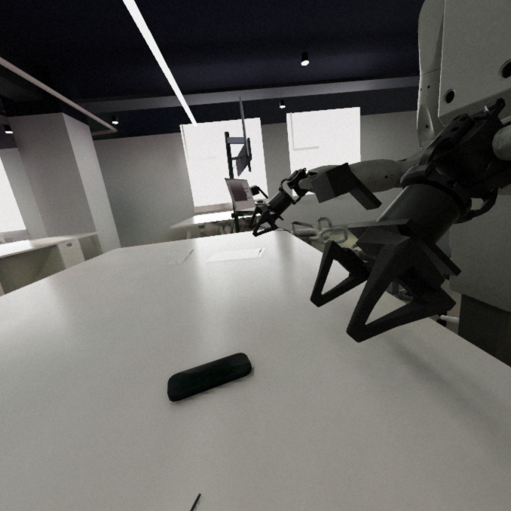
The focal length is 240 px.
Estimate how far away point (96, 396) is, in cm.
32.8
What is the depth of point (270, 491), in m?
0.200
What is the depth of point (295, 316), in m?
0.474
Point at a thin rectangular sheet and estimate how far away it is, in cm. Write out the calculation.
Location: (251, 254)
Opposite edges: (210, 256), (262, 252)
Apparent size = sqrt((262 - 210)**2 + (256 - 252)**2) = 52 px
Physical size ~ 24.3 cm
Distance = focal length * physical size / apparent size = 240 * 24.3 / 52 = 112.2 cm
